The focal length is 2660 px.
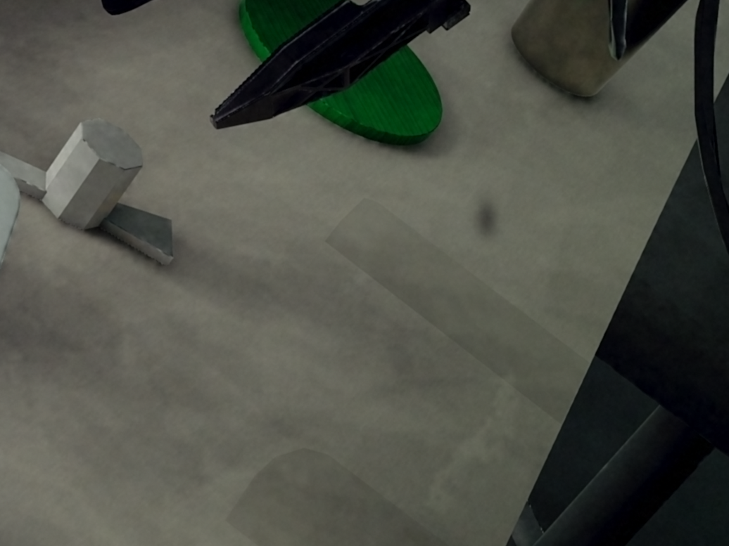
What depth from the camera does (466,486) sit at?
2.693ft

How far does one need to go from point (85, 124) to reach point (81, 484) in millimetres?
131

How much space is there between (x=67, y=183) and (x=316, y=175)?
137 mm

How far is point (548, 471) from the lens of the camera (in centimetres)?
240.6

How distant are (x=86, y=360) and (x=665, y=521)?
1.754 m

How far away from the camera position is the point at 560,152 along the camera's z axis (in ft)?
3.390

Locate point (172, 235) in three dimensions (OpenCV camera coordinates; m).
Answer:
(-0.059, -0.012, 0.820)

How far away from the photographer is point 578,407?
2.522 meters

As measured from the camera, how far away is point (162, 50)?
2.989ft

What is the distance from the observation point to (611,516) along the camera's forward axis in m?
1.976

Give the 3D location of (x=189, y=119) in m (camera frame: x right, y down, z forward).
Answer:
(-0.058, -0.052, 0.888)

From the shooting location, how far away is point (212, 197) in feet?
2.821

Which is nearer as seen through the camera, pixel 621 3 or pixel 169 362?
pixel 621 3

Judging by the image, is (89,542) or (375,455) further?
(375,455)

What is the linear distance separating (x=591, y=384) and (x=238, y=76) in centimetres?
167.0

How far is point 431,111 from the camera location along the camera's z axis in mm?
982

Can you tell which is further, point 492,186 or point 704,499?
point 704,499
